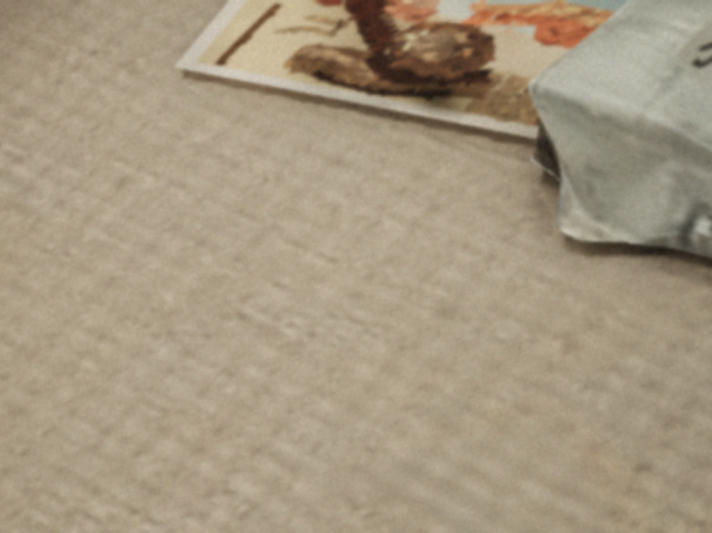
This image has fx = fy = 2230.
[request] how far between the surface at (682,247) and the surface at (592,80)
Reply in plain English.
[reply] Measured point to point, the surface at (682,247) and the surface at (592,80) are 4.9 cm apart.
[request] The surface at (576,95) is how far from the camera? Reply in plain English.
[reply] The range from the camera to the surface at (576,95) is 57.8 cm.
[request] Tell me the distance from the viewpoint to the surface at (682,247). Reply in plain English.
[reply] Along the camera's viewing axis, the surface at (682,247) is 57.3 cm out.
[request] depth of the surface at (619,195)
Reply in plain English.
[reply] From where the picture was taken, the surface at (619,195) is about 57.7 cm away.
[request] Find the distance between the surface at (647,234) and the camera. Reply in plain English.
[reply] In camera coordinates, the surface at (647,234) has a depth of 57.4 cm.
